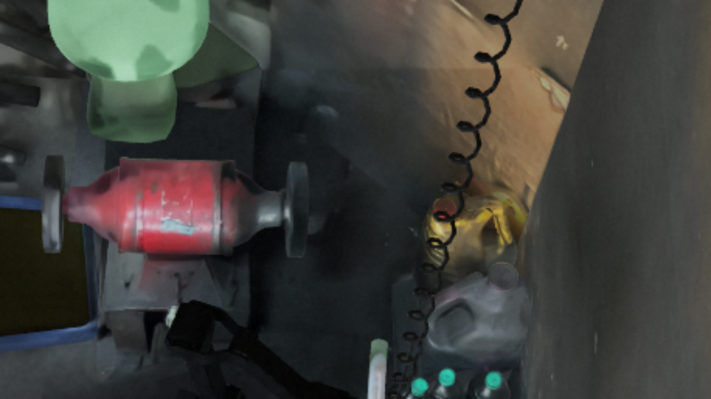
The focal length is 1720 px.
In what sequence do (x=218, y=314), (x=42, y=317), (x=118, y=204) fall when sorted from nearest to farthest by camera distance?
(x=218, y=314) → (x=118, y=204) → (x=42, y=317)

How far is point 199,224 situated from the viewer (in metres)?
3.164

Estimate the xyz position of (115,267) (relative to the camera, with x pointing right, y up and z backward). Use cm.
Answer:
(-46.1, -13.1, -331.9)

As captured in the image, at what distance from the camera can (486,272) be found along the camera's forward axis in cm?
325.2

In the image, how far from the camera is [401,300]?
11.325 ft

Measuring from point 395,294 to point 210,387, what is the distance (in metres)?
0.816

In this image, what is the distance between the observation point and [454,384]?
3.127 meters

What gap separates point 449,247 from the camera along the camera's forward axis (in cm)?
325.4

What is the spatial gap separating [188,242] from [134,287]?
7.30 inches

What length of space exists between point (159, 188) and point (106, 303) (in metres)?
0.274

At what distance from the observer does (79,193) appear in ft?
10.479

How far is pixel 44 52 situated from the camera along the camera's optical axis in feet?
12.065

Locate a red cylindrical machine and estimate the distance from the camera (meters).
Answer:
(138, 224), 3.152 meters

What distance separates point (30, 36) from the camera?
3.692 m

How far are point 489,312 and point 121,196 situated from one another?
703 mm

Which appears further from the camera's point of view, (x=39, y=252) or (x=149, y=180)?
(x=39, y=252)

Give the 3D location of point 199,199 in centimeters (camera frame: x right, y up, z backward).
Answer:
(-28.5, 0.0, -315.9)

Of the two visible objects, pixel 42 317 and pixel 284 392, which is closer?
pixel 284 392
